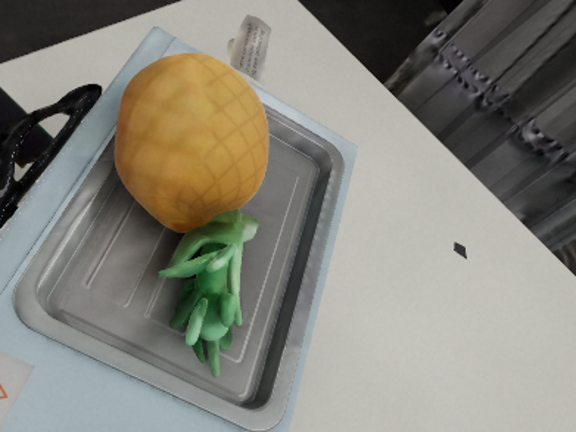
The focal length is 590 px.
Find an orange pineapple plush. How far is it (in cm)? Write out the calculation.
Position in the image: (168, 167)
Opposite edges: (131, 193), (253, 196)
Size in pixels = √((253 − 131)² + (196 − 193)²) = 122 px
Real size ≈ 6.6 cm
Distance from the camera = focal length × real size ÷ size in pixels = 590 × 6.6 ÷ 122 = 31.9 cm
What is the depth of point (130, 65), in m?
0.398
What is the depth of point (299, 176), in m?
0.427
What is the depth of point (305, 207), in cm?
41.4
